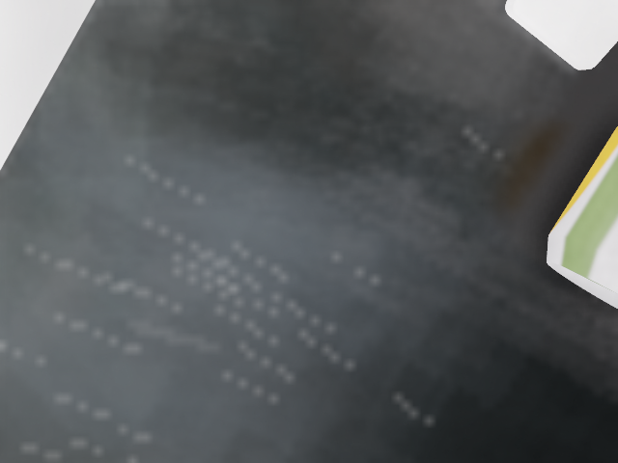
Query: does pixel [390, 145] sit further than 98 mm away from the lens
Return a boolean.
Result: true
Query: Compute the depth of pixel [136, 119] in camera coordinates.
Result: 159 mm
Query: please estimate depth for pixel [499, 123]
Result: 183 mm
Query: How far off is pixel [481, 93] from whoever took this picture?
Result: 179 mm
Query: Say whether pixel [236, 391] is located less than 90 mm from the camera that shot this. Return a boolean.
Result: false
Query: How far back from the lens is pixel [562, 117]?
Result: 187 mm
Query: distance from camera to pixel [444, 50]?
Result: 174 mm
